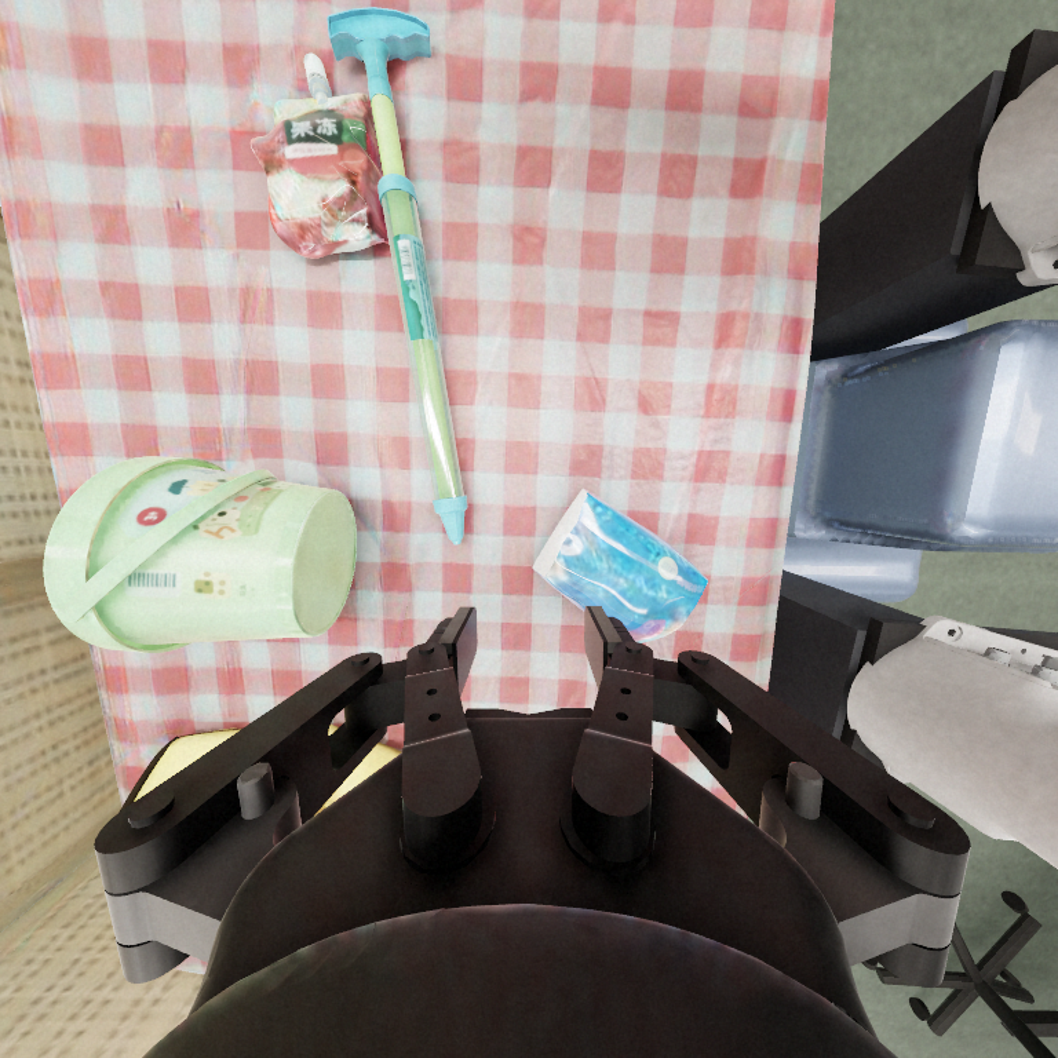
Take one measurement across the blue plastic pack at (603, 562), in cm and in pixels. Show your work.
Real span ≈ 13.4 cm
Edge pixels: (555, 530), (687, 617)
Span in the image = √((687 − 555)² + (617 − 530)²) = 158 px
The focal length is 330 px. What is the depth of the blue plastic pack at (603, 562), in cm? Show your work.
Depth = focal length × real span / span in the image = 330 × 13.4 / 158 = 28.0 cm
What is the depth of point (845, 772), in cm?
6.1
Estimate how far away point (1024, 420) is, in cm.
29.0
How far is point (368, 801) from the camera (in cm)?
5.8
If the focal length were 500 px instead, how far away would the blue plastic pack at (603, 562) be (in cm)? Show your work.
Depth = focal length × real span / span in the image = 500 × 13.4 / 158 = 42.4 cm
